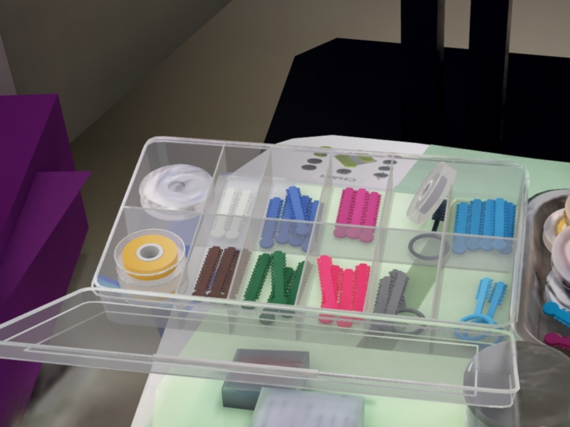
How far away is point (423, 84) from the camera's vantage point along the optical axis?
71.82 inches

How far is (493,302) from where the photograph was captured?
2.913 feet

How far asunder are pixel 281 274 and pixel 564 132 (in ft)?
3.95

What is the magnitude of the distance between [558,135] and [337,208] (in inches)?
43.69

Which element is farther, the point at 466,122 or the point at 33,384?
the point at 33,384

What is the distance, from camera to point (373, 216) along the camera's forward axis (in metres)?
0.97

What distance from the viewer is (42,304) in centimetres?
201.3

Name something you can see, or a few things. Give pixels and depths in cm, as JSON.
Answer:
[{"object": "clear spool", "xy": [419, 213], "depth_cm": 93.6}, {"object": "green ligature stick", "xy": [276, 256], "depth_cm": 93.0}, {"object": "blue ligature stick", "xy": [463, 210], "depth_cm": 96.8}]

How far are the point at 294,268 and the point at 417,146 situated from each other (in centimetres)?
23.8

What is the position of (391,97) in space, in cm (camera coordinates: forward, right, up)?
(210.9, 17.4, 19.2)

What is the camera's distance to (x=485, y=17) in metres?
1.72

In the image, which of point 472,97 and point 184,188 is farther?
point 472,97

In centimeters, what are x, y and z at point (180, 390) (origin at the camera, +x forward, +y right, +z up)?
(84.0, -6.8, -11.6)

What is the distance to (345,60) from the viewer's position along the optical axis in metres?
2.19

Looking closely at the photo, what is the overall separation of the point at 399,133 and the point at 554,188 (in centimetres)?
103.6

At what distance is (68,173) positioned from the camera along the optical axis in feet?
6.39

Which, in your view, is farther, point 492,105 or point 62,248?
point 62,248

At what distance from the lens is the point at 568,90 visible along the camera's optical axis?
6.863ft
